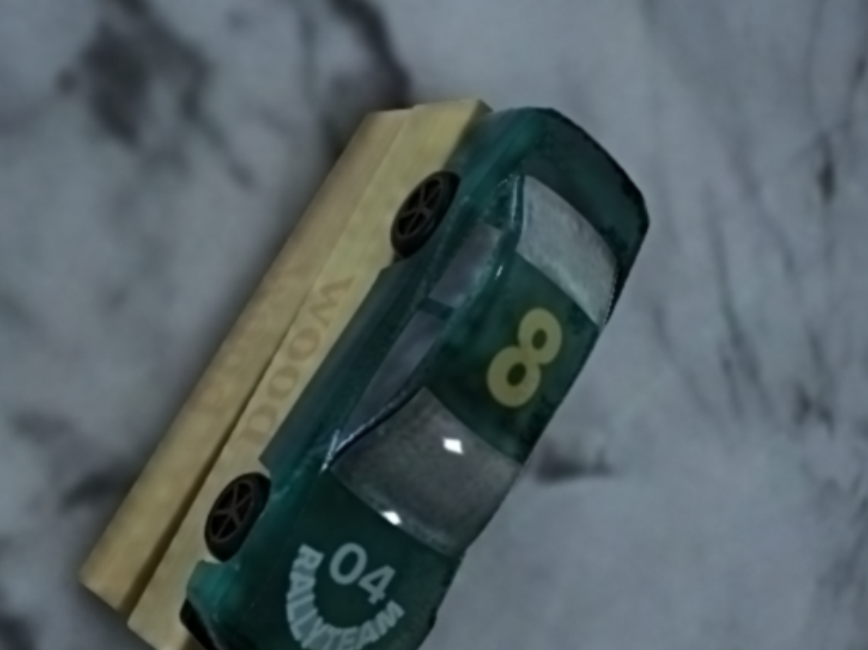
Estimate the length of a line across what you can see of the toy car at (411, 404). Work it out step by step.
Actual span ≈ 2.5 cm
Edges: (328, 352), (521, 473)
Span in pixels = √((521 − 328)² + (473 − 352)²) = 228 px
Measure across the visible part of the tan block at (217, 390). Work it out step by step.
Actual span ≈ 7.4 cm
Edges: (102, 599), (372, 112)
Span in pixels = √((372 − 102)² + (599 − 112)²) = 557 px
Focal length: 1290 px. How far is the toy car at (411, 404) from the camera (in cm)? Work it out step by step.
Depth = focal length × actual span ÷ span in pixels = 1290 × 2.5 ÷ 228 = 14.1 cm
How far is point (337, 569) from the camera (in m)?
0.14
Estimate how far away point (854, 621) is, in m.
0.25
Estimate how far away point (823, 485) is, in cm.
24.0
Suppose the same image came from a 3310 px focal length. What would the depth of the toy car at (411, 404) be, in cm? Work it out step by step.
Depth = focal length × actual span ÷ span in pixels = 3310 × 2.5 ÷ 228 = 36.3 cm
